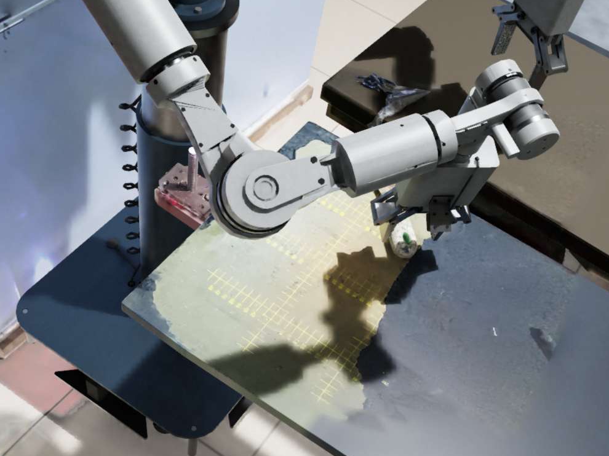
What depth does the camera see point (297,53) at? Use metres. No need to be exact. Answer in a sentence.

Point (297,53) sits about 2.4 m away.

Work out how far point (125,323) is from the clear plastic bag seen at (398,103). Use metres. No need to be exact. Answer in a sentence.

It comes to 0.8 m.

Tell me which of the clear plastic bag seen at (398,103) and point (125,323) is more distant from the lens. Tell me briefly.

Farther: point (125,323)

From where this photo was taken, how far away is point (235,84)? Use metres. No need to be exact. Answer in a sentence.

It's about 2.2 m away.

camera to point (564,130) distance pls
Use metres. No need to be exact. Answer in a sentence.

The depth is 1.3 m.

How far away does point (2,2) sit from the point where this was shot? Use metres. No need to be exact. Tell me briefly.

Roughly 1.3 m from the viewpoint.

